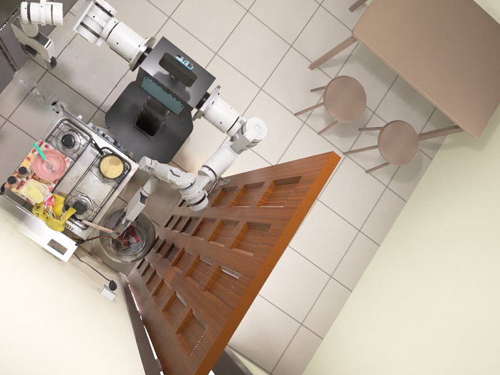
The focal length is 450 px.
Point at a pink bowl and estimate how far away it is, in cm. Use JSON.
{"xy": [42, 168], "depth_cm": 228.8}
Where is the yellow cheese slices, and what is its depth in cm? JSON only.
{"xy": [32, 189], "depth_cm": 225.7}
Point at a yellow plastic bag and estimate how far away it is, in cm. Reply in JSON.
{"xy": [53, 222], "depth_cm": 220.5}
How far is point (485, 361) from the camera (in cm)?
222.1
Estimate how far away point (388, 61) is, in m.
2.833
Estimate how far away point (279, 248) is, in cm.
121.0
